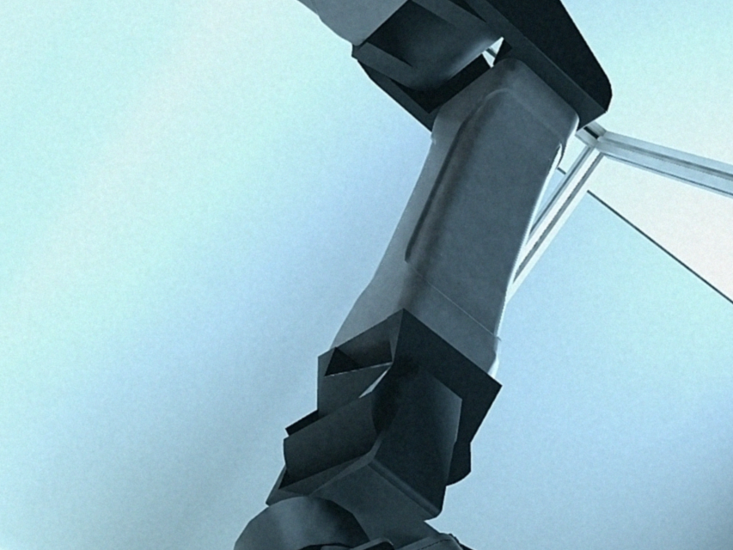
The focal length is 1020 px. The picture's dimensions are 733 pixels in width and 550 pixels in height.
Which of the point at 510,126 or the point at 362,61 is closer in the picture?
the point at 510,126

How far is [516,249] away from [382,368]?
0.110 meters

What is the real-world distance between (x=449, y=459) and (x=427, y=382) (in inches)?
1.23

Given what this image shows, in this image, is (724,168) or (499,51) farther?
(724,168)

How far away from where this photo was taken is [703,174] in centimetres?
121.2

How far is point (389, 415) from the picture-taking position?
1.282ft

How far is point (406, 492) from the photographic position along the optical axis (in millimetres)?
378

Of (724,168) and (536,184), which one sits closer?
(536,184)

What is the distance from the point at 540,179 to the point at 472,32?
0.085 m

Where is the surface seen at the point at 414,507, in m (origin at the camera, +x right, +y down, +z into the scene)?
(0.018, 0.088, 0.383)

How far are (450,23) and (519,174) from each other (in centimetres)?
8.7

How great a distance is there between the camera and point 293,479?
43.3 cm

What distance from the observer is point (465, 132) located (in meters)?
0.511

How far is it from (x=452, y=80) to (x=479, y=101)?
68 mm

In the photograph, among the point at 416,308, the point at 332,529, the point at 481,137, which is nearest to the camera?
the point at 332,529

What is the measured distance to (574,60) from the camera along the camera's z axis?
1.758ft

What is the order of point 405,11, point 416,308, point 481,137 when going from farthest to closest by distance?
point 405,11 → point 481,137 → point 416,308

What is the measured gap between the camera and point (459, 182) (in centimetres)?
48.2

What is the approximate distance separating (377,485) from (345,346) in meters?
0.085

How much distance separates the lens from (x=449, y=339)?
16.79 inches

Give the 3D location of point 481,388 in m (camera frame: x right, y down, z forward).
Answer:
(0.048, 0.048, 0.428)

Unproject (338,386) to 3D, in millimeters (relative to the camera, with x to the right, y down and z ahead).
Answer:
(-12, 48, 440)

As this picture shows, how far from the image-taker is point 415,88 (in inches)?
22.58
